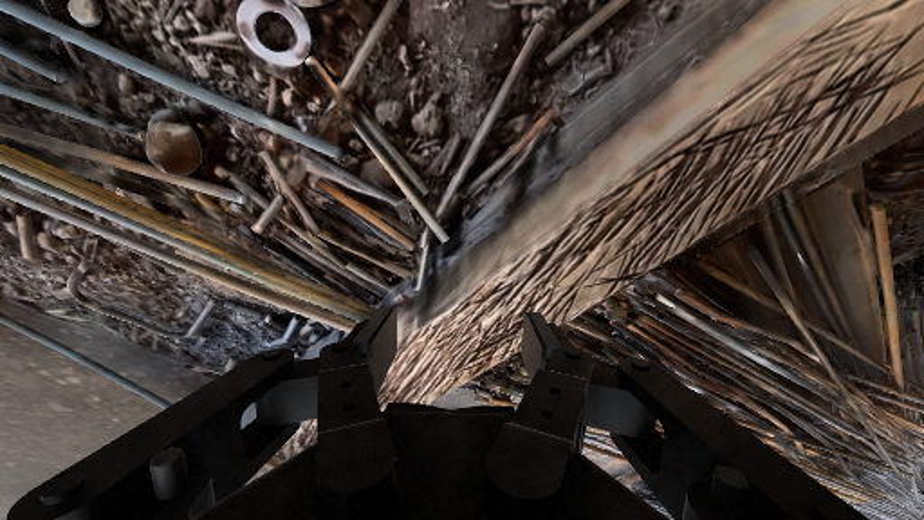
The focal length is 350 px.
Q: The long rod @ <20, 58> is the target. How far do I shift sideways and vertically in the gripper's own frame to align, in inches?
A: Left: 10.0 in, then up: 5.3 in
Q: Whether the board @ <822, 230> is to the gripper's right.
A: Yes
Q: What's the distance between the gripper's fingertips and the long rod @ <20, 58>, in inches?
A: 11.6 in
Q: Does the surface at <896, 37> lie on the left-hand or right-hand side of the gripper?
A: Right
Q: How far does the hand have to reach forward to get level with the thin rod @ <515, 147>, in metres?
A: 0.110 m
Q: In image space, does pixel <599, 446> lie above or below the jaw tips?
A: Below
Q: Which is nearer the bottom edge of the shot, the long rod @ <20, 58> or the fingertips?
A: The fingertips
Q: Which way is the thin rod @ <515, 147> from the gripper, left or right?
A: Right
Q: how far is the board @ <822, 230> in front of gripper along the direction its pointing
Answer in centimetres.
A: 13.4 cm
